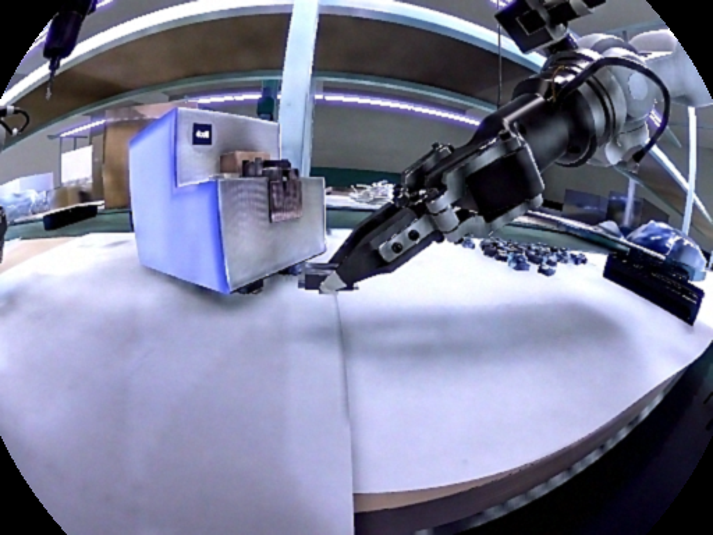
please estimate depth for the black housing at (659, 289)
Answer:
0.214 meters.
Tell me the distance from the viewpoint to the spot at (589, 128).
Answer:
0.108 meters.
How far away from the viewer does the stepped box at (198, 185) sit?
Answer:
0.149 meters.
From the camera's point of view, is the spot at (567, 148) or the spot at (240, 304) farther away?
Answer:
The spot at (240, 304).
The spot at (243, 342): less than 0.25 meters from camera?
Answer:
Yes.
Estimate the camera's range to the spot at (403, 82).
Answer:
0.693 meters.
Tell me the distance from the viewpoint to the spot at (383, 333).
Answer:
0.171 meters.
